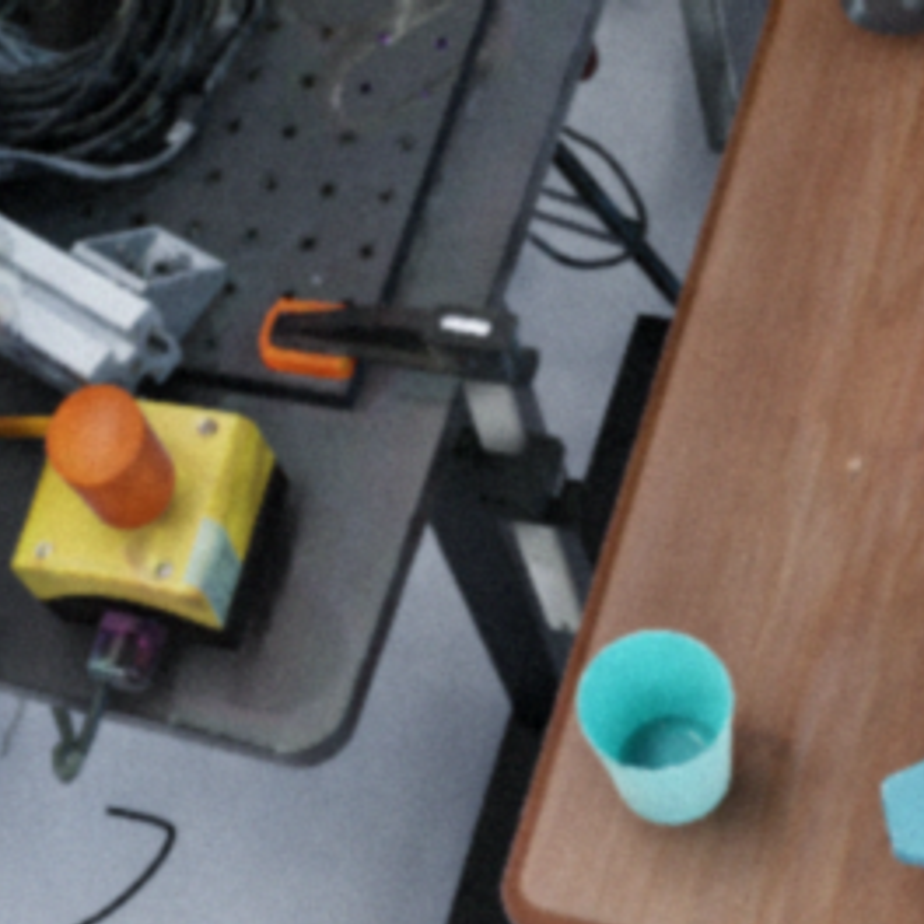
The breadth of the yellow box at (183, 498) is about 9.0 cm.
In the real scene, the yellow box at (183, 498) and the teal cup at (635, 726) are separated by 18.0 cm, point to point.
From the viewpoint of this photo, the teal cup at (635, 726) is 72.7 cm away.
